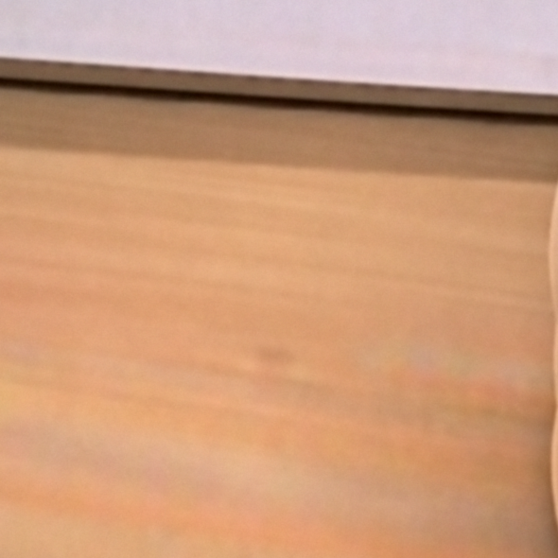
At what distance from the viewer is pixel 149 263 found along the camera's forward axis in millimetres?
473

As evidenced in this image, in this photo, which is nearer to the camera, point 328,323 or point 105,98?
point 328,323

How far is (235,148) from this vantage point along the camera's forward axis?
485mm

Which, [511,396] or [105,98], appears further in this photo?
[105,98]

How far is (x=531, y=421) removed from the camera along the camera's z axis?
447 mm

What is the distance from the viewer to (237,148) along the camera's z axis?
1.592 feet

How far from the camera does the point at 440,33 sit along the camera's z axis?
46.8 cm

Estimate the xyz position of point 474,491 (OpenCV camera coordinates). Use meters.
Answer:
(0.034, 0.037, 0.440)

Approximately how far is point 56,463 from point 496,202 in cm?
9.6

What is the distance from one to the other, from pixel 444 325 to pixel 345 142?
46 millimetres

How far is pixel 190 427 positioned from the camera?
1.486 ft

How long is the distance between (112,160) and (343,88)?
0.049m

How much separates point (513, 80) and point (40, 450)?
0.111m

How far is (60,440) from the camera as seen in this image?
17.88 inches

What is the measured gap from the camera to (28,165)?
48.8 centimetres

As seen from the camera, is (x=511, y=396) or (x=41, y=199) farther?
(x=41, y=199)

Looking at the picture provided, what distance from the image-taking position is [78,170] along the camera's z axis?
48.6cm

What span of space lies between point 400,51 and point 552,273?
0.115 metres

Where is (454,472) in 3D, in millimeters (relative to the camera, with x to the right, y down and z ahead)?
(31, 34, 443)

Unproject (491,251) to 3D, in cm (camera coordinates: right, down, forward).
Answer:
(4.0, -0.5, 46.7)
